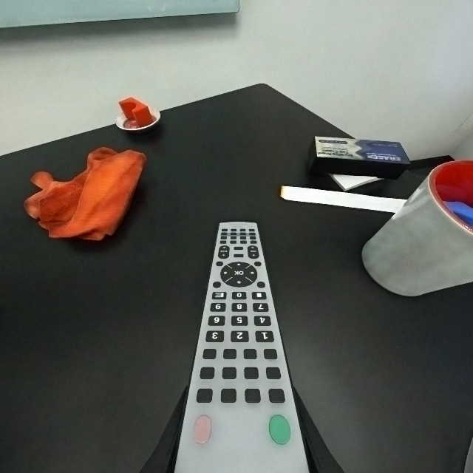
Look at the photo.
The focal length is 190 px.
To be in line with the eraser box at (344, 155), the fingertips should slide 5.9 inches to the right.
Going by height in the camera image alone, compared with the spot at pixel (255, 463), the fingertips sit higher.
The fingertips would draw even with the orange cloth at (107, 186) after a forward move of 6.8 inches.
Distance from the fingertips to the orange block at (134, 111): 17.3 inches.
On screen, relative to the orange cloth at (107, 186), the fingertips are lower.
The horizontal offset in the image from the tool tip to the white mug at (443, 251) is 5.8 inches to the right.
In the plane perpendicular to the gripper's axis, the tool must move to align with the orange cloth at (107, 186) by 6.9 inches to the left and 5.2 inches up.
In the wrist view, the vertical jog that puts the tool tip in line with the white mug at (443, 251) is 2.5 inches up.
